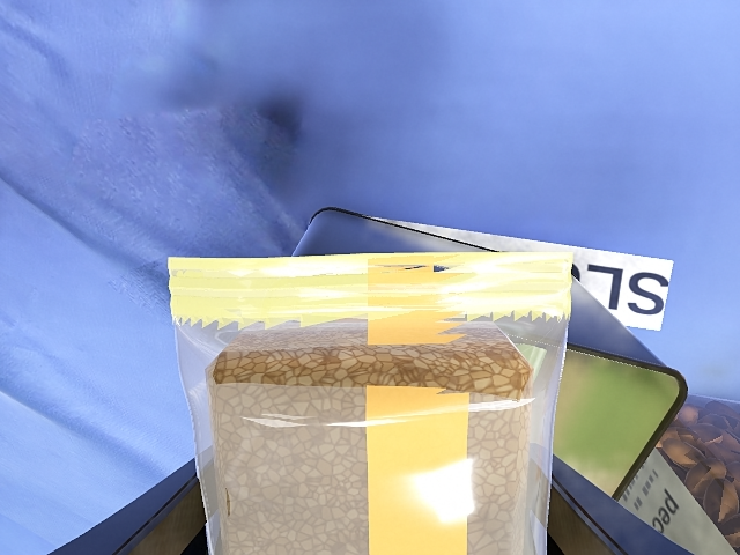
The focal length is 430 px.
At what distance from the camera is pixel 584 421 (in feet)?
0.55

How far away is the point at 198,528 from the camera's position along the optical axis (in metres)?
0.07

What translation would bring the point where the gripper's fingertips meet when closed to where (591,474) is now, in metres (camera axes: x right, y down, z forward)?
(0.079, 0.030, 0.063)

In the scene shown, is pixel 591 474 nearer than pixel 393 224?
Yes

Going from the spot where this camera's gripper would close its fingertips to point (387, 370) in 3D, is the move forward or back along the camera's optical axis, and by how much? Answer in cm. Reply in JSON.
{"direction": "back", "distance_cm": 2.5}

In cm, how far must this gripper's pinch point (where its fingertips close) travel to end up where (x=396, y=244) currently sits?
9.1

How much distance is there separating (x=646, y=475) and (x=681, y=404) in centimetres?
9.0

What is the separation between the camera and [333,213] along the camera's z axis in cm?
18.4

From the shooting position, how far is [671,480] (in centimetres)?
18.0

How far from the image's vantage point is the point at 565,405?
0.18 metres

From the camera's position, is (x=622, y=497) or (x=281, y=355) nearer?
(x=281, y=355)

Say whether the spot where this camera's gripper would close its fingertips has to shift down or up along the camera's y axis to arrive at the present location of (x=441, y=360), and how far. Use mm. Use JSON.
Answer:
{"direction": "up", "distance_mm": 28}

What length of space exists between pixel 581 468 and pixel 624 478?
2.4 cm

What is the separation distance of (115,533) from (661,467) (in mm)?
209

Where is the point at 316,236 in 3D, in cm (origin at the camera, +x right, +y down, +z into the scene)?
(-1.9, -1.4, 15.3)

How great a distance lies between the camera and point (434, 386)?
68 mm

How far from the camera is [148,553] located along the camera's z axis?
0.199ft

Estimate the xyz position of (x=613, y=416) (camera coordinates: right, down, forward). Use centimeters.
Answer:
(8.6, 4.9, 15.3)

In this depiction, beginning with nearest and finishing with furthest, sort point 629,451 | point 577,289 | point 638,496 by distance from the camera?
point 629,451 < point 577,289 < point 638,496

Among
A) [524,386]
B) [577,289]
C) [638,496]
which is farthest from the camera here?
[638,496]

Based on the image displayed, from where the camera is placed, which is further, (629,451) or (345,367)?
(629,451)

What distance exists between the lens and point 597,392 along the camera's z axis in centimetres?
16.5

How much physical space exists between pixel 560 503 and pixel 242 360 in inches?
2.23

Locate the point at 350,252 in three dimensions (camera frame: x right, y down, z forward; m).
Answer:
(-0.006, -0.008, 0.146)

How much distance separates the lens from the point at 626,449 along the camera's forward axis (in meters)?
0.14

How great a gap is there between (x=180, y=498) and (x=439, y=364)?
4.7cm

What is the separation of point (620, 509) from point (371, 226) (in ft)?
0.44
